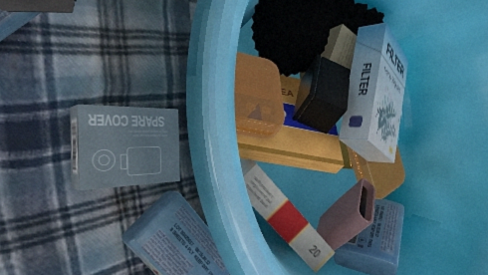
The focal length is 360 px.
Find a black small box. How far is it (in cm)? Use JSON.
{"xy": [330, 99], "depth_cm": 23.6}
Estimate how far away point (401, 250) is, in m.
0.31
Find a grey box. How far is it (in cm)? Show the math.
Location: (110, 138)
Edges: (124, 106), (125, 186)
Size in the image = sqrt((125 - 124)**2 + (186 - 106)**2) = 80 px
Physical size ~ 4.7 cm
Depth = focal length * physical size / size in the image = 360 * 4.7 / 80 = 21.1 cm
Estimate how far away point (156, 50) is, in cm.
24.5
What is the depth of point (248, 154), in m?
0.23
